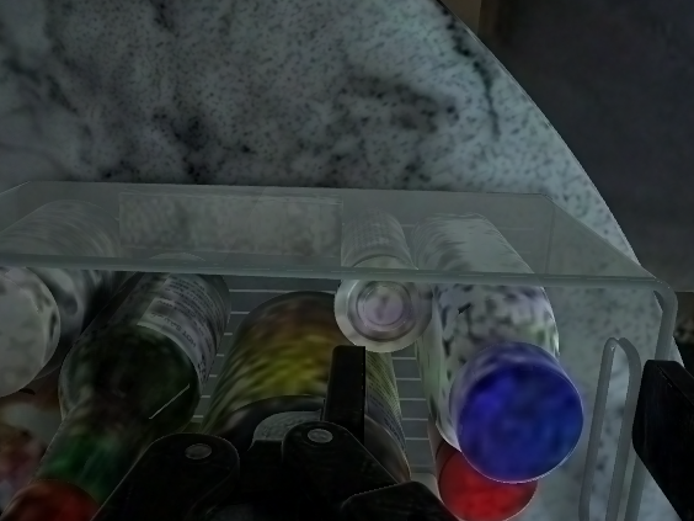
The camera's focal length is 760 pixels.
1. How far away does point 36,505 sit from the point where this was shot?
18.3cm
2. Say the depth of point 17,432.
26.1cm
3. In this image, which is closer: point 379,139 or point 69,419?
Point 69,419
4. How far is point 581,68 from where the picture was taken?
60.7cm
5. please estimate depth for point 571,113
61.2cm
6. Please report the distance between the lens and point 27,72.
32.6cm
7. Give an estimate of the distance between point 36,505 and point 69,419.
4.6cm
